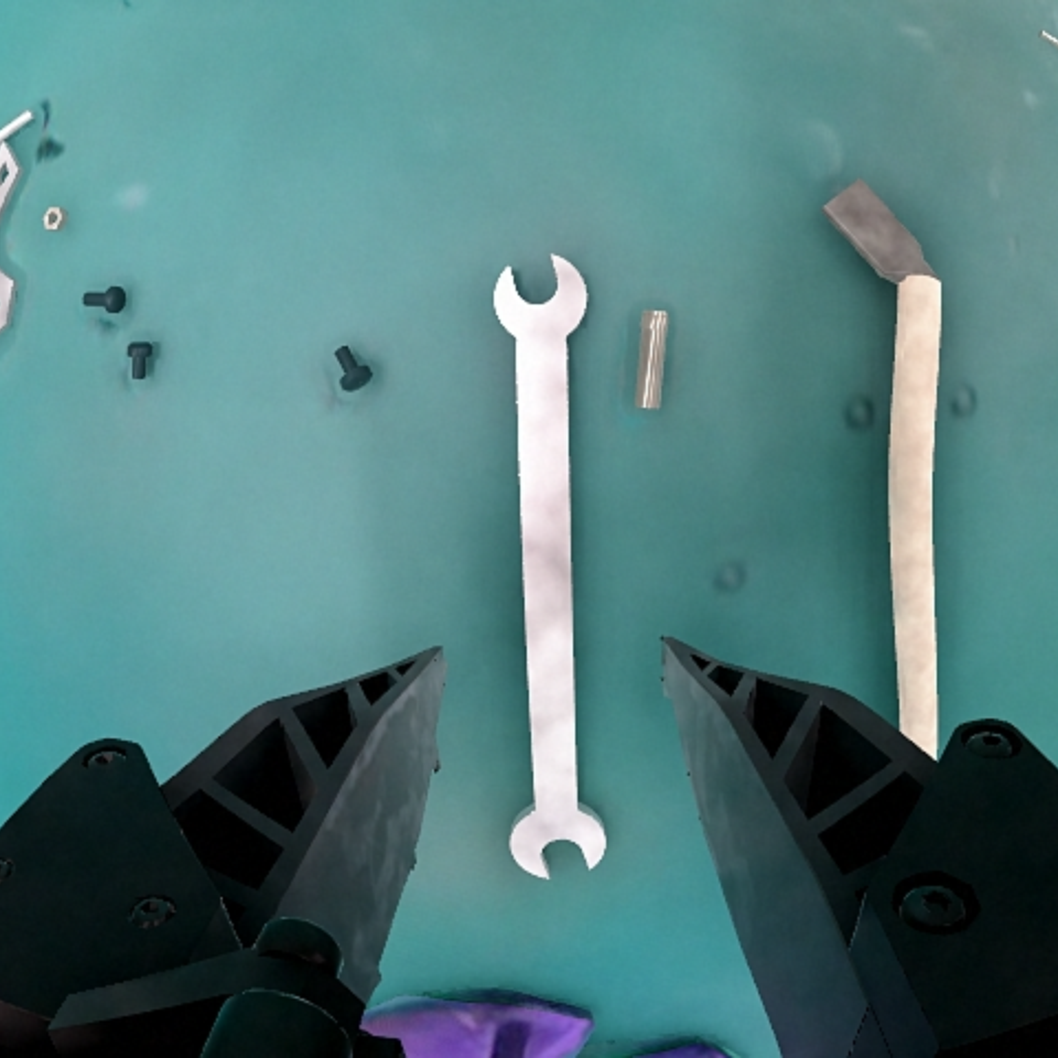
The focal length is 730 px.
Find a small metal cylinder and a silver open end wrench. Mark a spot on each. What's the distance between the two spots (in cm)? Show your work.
Small metal cylinder: at (649, 331), depth ≈ 13.2 cm
Silver open end wrench: at (554, 743), depth ≈ 15.2 cm
Gap across the image ≈ 8.5 cm
Depth gap = 15.2 - 13.2 = 2.0 cm
Distance = √(gap across the image² + depth gap²) = √(8.5² + 2.0²) = 8.7 cm
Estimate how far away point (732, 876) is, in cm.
7.4
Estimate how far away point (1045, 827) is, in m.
0.04
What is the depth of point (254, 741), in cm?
7.3
